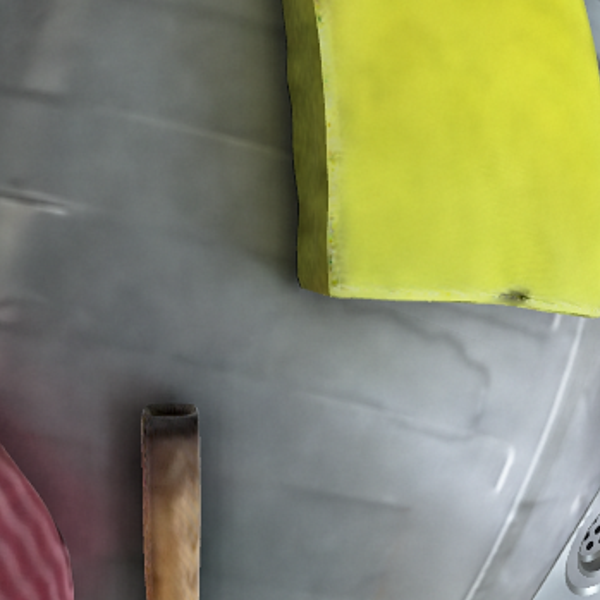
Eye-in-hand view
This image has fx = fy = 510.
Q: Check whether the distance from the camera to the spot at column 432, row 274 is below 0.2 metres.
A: yes
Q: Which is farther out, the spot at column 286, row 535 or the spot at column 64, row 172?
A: the spot at column 286, row 535
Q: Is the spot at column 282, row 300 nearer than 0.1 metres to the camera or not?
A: no
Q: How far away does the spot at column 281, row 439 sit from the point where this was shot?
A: around 0.133 metres
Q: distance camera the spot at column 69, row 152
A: around 0.113 metres
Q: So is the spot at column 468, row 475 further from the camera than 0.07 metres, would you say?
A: yes
